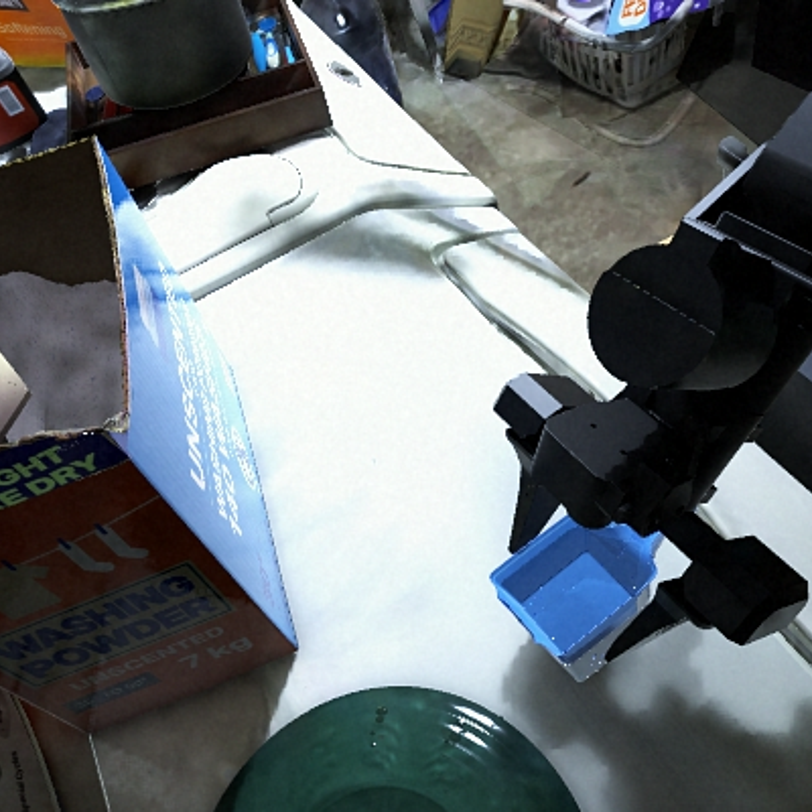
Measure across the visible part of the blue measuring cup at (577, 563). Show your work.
Physical size ≈ 6.5 cm
Endpoints: (549, 527), (620, 617)
Apparent size = sqrt((620 - 549)^2 + (617 - 527)^2) = 115 px
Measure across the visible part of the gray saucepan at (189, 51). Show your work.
Physical size ≈ 17.8 cm
Endpoints: (87, 60), (251, 46)
Apparent size = sqrt((251 - 87)^2 + (60 - 46)^2) = 165 px
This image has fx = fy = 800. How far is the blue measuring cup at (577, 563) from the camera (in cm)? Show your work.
Depth = focal length * physical size / apparent size = 800 * 6.5 / 115 = 45.2 cm
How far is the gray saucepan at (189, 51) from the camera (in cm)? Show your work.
Depth = focal length * physical size / apparent size = 800 * 17.8 / 165 = 86.3 cm
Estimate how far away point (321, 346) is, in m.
0.72
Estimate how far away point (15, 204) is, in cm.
55.4
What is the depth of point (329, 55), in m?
1.13
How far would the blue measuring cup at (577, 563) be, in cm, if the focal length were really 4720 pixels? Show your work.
Depth = focal length * physical size / apparent size = 4720 * 6.5 / 115 = 266.8 cm
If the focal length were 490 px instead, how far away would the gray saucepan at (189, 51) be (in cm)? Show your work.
Depth = focal length * physical size / apparent size = 490 * 17.8 / 165 = 52.9 cm
